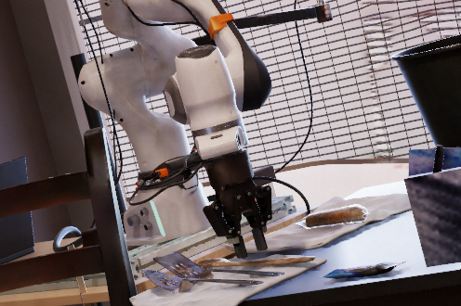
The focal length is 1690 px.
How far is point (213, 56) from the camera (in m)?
2.773
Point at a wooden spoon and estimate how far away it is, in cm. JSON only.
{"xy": [218, 262], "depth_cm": 290.0}
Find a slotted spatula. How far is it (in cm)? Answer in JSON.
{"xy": [170, 261], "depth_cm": 288.3}
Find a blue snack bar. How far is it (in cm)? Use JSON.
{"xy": [347, 271], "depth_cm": 255.5}
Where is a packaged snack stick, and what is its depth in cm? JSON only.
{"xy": [332, 215], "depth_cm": 309.2}
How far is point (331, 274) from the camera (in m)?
2.573
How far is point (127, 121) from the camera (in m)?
3.342
